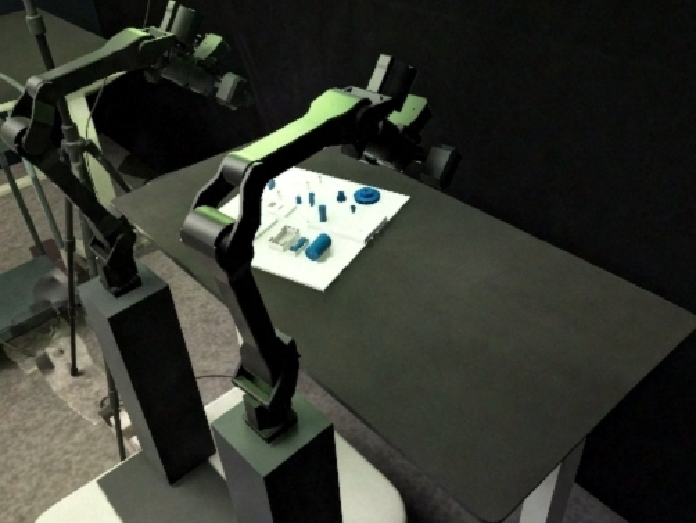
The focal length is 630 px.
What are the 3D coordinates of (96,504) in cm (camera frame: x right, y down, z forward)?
(-61.9, 59.7, 153.2)

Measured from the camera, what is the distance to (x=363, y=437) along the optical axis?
6.599 ft

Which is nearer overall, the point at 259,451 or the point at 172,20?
the point at 259,451

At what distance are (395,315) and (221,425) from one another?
37.9 centimetres

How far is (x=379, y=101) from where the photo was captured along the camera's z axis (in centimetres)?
84.8

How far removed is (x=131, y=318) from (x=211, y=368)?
1058mm

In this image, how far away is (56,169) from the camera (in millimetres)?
1077

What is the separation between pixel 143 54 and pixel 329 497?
831 millimetres

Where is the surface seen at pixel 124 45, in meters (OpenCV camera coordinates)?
(-0.383, -0.369, 1.068)

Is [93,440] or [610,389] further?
[93,440]

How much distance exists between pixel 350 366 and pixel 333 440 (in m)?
0.129

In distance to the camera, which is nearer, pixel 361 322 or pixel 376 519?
pixel 361 322

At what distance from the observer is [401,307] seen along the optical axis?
120.1 centimetres

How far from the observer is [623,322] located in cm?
114.2

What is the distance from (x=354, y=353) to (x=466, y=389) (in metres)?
0.203

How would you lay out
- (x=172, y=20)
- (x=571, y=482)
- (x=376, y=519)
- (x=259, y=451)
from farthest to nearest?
(x=376, y=519)
(x=571, y=482)
(x=172, y=20)
(x=259, y=451)

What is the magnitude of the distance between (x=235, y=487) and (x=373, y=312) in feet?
1.298

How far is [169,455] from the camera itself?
151.3cm

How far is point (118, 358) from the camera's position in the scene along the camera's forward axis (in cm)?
131.4

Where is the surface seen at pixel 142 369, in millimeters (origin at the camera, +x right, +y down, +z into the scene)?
(-441, 231, 1337)

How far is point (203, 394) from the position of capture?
2.182 m

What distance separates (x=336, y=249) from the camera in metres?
1.349

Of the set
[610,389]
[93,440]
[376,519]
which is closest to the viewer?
[610,389]
